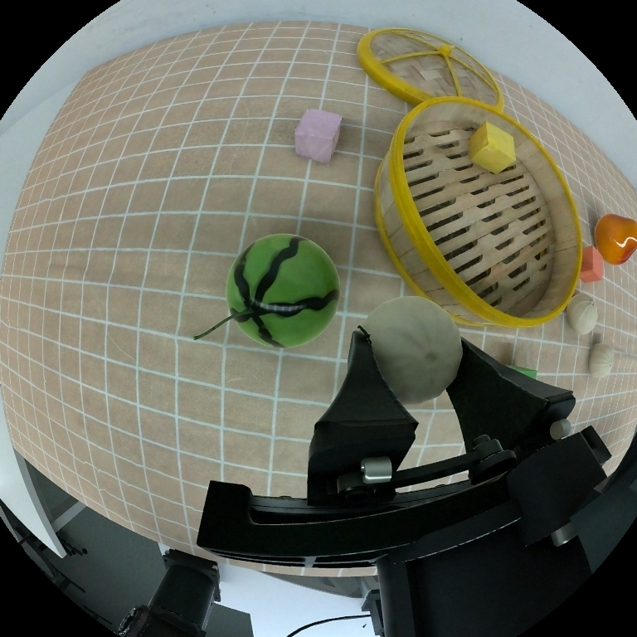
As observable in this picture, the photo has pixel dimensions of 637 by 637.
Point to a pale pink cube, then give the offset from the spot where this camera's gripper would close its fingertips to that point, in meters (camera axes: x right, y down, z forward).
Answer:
(316, 138), offset (-0.044, -0.164, 0.057)

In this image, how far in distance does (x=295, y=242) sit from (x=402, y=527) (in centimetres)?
14.2

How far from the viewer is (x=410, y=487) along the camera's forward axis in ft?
0.708

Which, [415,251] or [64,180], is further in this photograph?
[64,180]

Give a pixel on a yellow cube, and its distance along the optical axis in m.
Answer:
(494, 146), 0.157 m

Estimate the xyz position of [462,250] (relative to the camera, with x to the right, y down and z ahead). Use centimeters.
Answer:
(13.9, -6.5, 21.7)

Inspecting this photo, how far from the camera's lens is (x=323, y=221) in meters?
0.212

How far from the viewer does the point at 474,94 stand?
196 millimetres

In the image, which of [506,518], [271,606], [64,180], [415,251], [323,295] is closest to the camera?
[506,518]

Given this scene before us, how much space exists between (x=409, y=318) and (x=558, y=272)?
9.34 inches

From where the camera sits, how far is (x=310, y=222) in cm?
21.2

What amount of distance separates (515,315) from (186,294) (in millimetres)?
300

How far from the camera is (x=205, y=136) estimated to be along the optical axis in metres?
0.209

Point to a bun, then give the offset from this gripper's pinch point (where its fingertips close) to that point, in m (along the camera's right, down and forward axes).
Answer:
(421, 341), offset (-0.003, -0.005, -0.030)

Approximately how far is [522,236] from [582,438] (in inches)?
9.78

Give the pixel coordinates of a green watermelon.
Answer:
(294,294)

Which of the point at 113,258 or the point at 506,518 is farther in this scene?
the point at 113,258

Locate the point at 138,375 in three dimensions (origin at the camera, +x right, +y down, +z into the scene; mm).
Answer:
(-176, 56, 207)

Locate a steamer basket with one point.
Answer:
[464,114]

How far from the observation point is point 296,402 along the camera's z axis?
8.14 inches

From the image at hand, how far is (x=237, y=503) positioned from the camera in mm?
49

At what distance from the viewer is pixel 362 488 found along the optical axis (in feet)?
0.151
